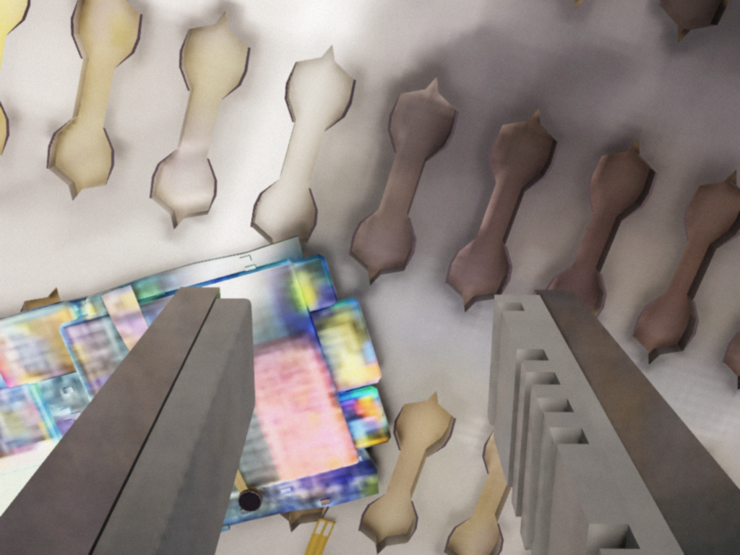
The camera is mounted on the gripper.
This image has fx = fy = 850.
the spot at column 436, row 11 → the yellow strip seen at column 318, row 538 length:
8.6 centimeters
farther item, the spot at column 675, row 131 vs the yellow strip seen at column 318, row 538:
the yellow strip seen at column 318, row 538
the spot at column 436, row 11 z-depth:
11.5 centimeters
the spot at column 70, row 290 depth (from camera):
12.8 centimeters
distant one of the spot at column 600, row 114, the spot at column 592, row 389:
the spot at column 600, row 114
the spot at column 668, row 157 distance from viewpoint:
12.1 centimeters
